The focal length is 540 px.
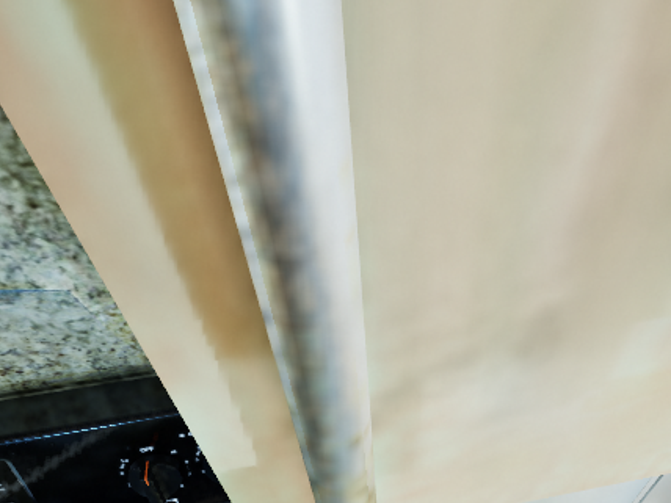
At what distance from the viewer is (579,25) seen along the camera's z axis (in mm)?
78

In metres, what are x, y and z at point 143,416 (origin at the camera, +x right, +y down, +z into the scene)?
(-0.177, 0.157, 0.530)

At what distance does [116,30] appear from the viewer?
0.075 m

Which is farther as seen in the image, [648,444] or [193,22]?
[648,444]

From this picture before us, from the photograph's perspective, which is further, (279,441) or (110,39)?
(279,441)

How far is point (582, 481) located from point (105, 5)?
212 millimetres

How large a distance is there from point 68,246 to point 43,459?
0.222m

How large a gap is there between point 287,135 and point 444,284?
0.245ft

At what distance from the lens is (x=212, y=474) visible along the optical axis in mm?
552

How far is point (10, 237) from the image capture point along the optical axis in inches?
18.04

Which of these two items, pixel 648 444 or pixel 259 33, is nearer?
pixel 259 33

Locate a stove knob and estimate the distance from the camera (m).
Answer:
[166,480], 0.549 m

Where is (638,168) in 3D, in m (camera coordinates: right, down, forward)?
(0.057, -0.015, 0.096)

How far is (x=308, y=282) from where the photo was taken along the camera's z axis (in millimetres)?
55

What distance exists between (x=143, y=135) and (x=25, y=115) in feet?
0.047

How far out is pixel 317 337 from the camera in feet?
0.200

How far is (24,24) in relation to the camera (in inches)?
2.90

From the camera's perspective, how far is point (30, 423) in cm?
53.9
